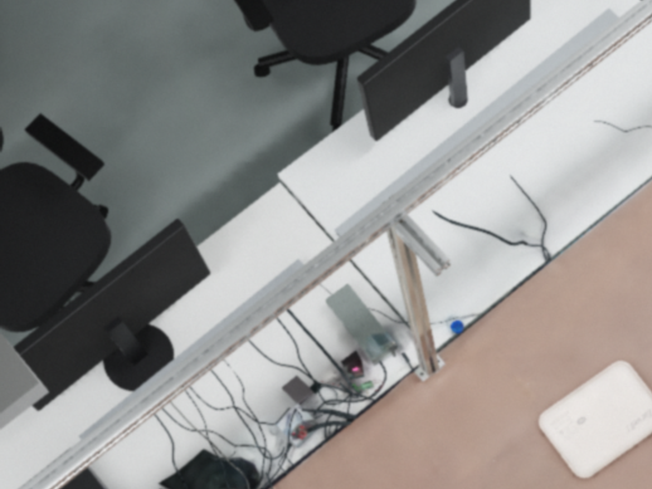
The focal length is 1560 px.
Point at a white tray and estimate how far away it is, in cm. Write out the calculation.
Position in the image: (578, 424)
Edges: (557, 451), (647, 387)
Apparent size = √((647 − 557)² + (451 − 387)²) = 110 px
Physical size ≈ 30.6 cm
Depth = focal length × physical size ÷ apparent size = 1560 × 30.6 ÷ 110 = 434.0 cm
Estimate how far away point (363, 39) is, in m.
5.026
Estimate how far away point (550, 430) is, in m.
4.281
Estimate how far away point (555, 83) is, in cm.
334.6
